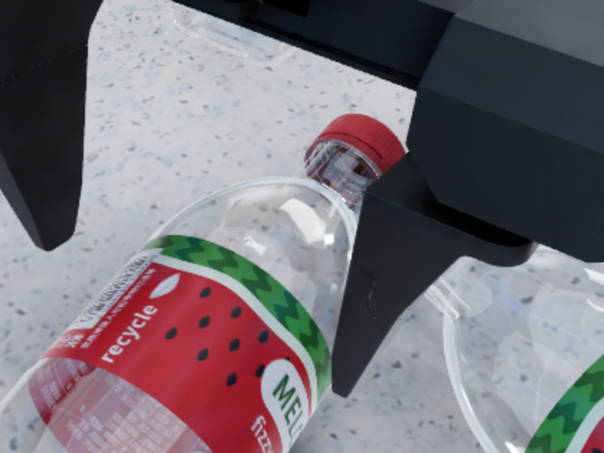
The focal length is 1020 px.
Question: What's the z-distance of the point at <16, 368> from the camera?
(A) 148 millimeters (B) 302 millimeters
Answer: B

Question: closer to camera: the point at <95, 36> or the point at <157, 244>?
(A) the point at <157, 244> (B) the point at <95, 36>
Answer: A

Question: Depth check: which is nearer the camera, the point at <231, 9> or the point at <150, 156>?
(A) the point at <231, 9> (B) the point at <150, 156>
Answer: A

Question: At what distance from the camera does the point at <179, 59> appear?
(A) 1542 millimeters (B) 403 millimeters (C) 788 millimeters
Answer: B

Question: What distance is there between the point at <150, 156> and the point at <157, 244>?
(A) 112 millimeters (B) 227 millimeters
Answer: A

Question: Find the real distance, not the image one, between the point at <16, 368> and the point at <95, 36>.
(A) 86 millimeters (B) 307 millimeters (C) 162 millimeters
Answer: C

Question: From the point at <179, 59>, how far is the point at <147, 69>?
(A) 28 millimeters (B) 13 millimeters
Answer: B

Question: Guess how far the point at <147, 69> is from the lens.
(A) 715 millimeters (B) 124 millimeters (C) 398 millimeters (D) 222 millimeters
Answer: C

